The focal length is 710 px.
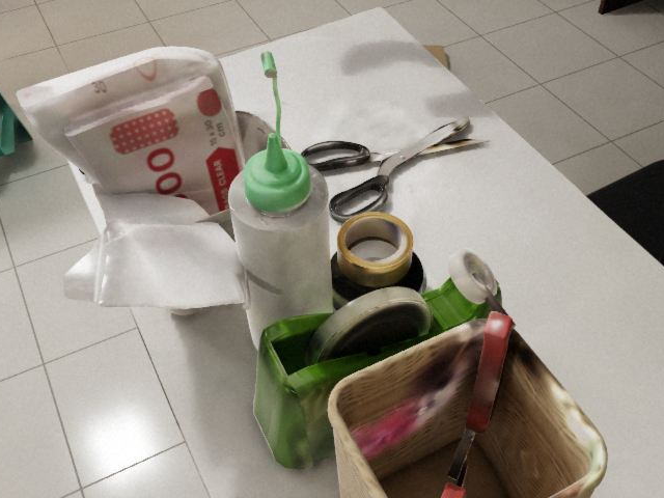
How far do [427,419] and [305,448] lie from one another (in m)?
0.096

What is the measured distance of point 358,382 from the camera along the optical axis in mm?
420

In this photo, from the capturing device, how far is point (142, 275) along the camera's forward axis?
1.614 feet

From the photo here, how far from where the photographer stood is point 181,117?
0.545 m

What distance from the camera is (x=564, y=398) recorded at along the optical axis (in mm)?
404

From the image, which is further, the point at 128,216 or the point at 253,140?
the point at 253,140

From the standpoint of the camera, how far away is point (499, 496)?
0.519 m

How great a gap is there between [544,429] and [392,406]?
0.313 feet

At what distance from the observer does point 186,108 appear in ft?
1.786

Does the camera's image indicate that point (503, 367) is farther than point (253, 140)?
No

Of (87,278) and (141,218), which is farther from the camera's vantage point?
(141,218)

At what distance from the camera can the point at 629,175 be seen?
4.289ft

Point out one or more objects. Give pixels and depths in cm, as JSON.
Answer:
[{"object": "gold roll", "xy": [351, 269], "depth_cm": 59.2}, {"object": "black handled scissors", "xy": [427, 147], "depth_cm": 77.4}, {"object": "white packet", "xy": [135, 270], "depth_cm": 49.4}]

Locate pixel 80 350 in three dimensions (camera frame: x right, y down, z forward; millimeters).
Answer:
(-527, 212, 1478)

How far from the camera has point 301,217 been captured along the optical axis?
476 mm

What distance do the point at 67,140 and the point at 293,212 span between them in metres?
0.190

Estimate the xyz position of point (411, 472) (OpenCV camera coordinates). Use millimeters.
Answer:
(60, 170, 536)

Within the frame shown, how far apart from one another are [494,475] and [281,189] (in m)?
0.270
